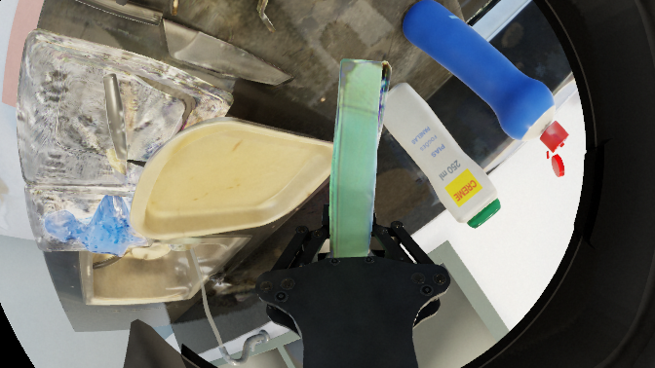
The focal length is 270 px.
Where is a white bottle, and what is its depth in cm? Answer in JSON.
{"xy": [460, 188], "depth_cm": 33.6}
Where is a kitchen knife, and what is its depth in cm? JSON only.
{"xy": [185, 43], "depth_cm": 19.9}
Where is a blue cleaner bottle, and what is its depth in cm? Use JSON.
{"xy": [463, 47], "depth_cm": 26.0}
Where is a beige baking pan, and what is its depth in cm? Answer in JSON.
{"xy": [276, 172], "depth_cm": 42.4}
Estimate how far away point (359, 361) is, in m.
0.077
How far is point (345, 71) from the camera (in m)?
0.118
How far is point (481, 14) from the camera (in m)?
0.444
